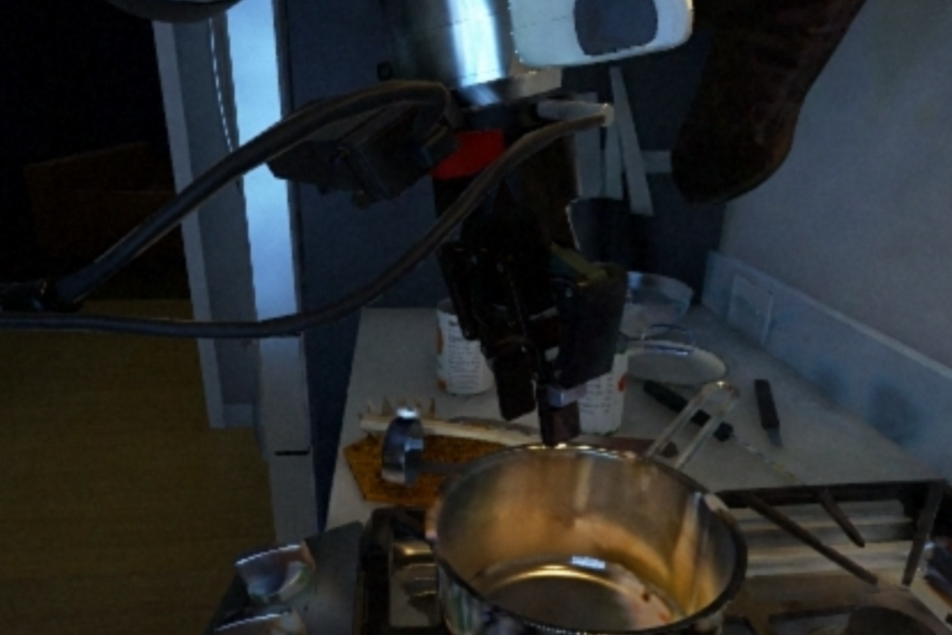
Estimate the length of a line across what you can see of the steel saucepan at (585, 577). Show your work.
True size ≈ 15.7 cm
Opposite edges: (434, 584), (746, 570)
Size in pixels = sqrt((746 - 434)^2 + (584 - 570)^2) = 312 px
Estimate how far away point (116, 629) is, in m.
1.674
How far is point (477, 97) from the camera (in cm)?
28.4
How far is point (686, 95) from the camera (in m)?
1.121
